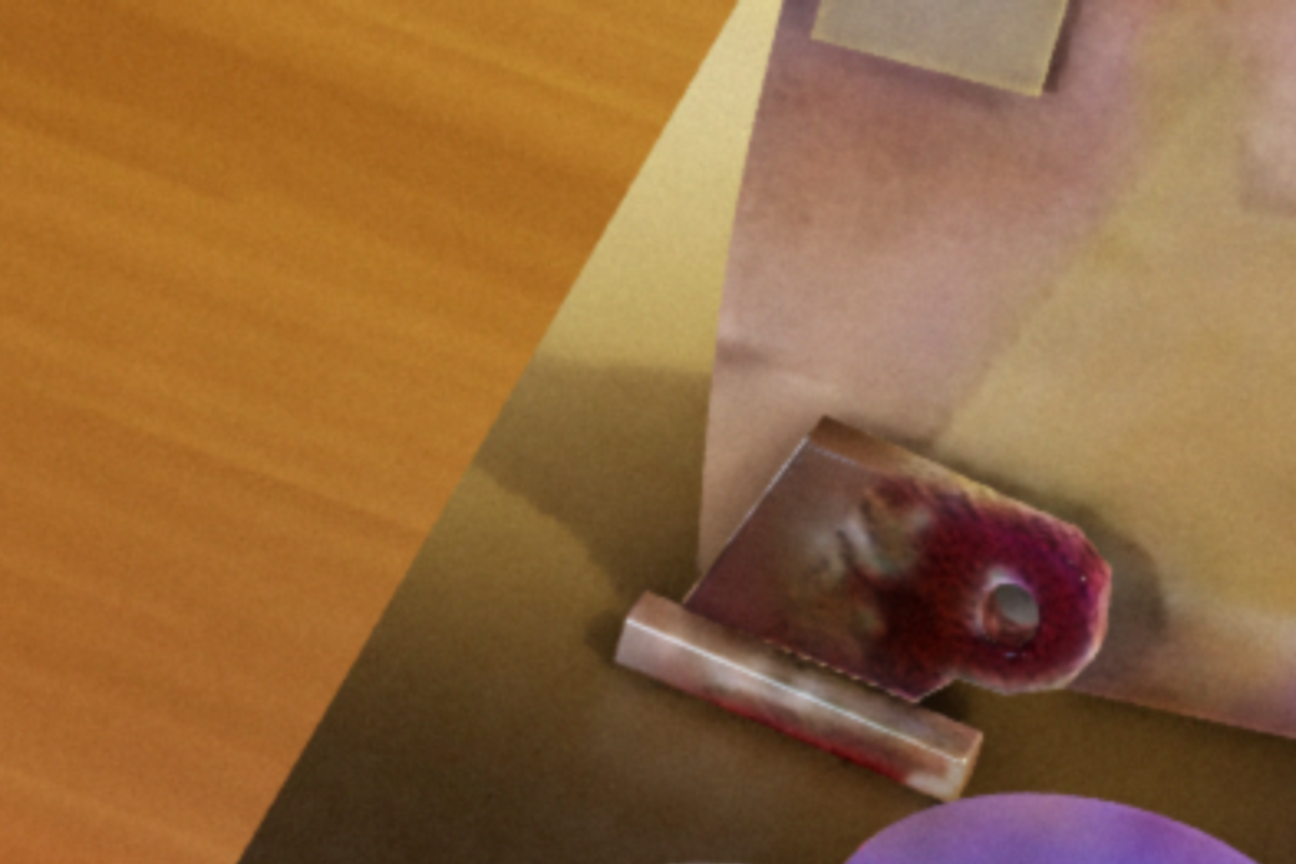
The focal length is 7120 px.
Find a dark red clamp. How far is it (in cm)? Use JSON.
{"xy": [760, 634], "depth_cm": 150.9}
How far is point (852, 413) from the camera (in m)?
1.492
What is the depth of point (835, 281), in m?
1.470
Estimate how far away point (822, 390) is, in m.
1.489
